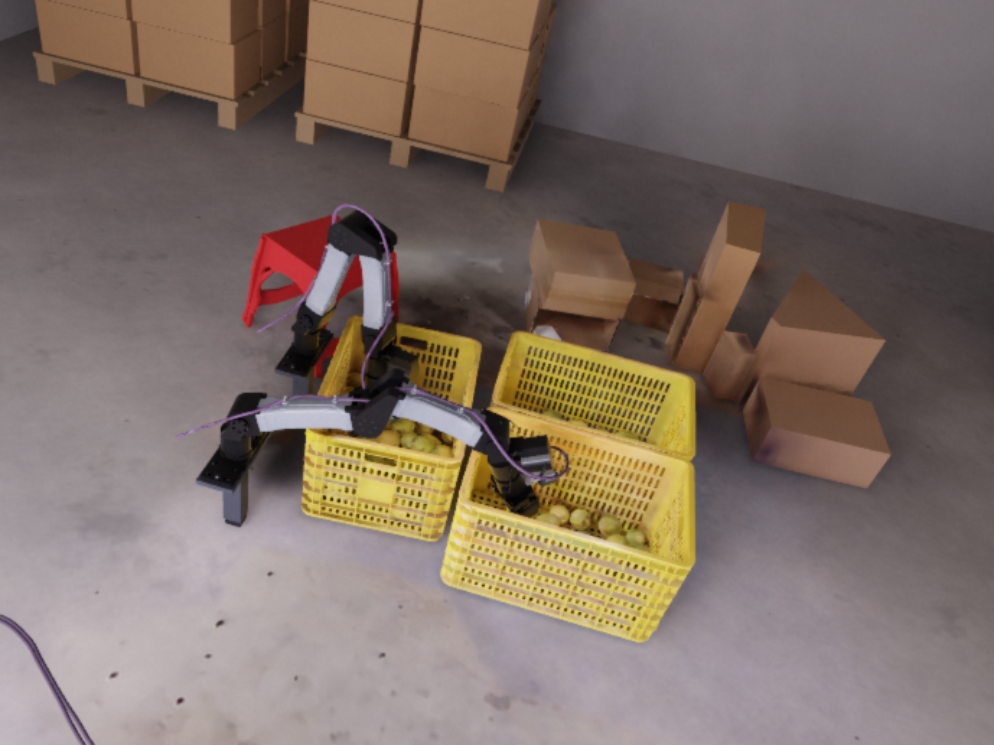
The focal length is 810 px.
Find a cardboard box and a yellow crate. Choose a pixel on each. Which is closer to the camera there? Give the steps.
Cardboard box: at (812, 358), depth ≈ 239.4 cm
Yellow crate: at (675, 436), depth ≈ 205.7 cm
Compare the depths: 205.7 < 239.4
Closer to the camera: yellow crate
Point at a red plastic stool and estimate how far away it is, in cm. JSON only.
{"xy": [305, 243], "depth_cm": 225.9}
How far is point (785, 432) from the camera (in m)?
2.234
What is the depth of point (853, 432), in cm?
226.8
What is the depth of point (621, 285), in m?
2.466
